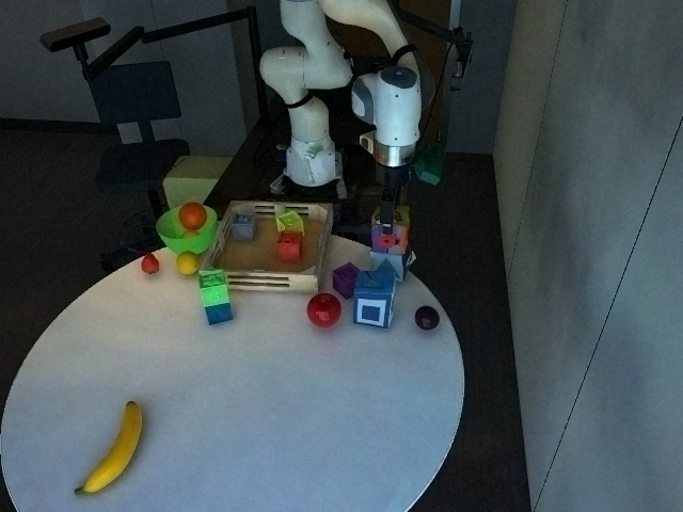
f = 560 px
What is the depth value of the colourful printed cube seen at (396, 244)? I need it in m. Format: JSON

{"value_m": 1.26}

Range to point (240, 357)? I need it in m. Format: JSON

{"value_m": 1.16}

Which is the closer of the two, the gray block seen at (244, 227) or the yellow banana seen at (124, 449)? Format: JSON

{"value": "yellow banana"}

